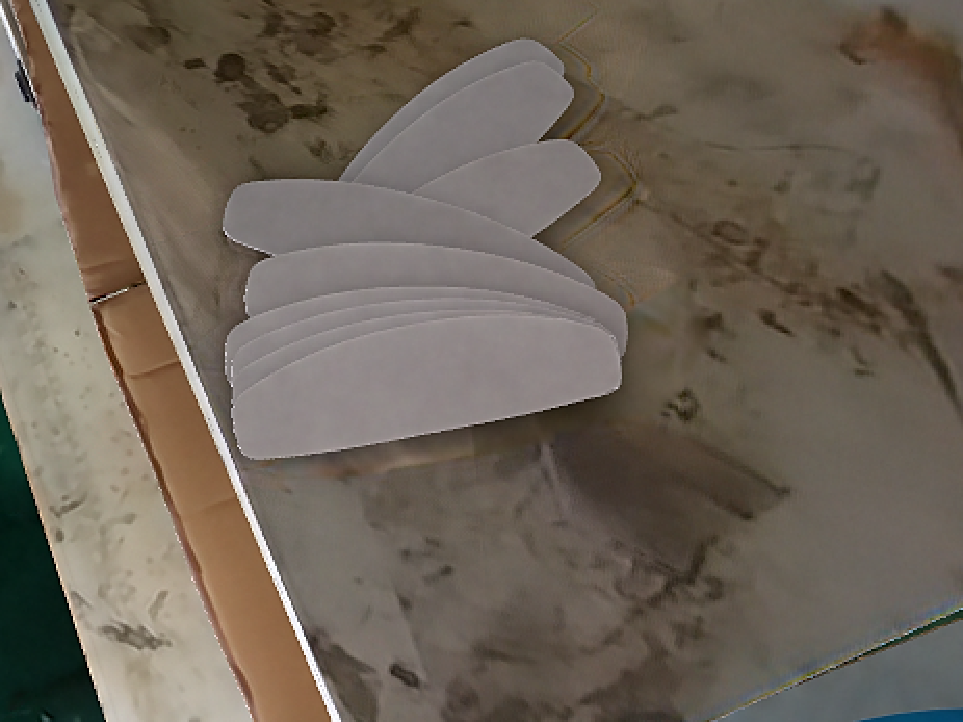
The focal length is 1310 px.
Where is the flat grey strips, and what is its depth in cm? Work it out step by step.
Pixel: (496, 356)
Endpoints: (233, 415), (613, 341)
Apparent size = √((613 - 233)² + (415 - 341)²) = 387 px
Actual size ≈ 14.6 cm
Distance = focal length · actual size / apparent size = 1310 · 14.6 / 387 = 49.4 cm
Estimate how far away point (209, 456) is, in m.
0.783
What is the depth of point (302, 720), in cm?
73.3
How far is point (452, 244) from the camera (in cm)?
50.8
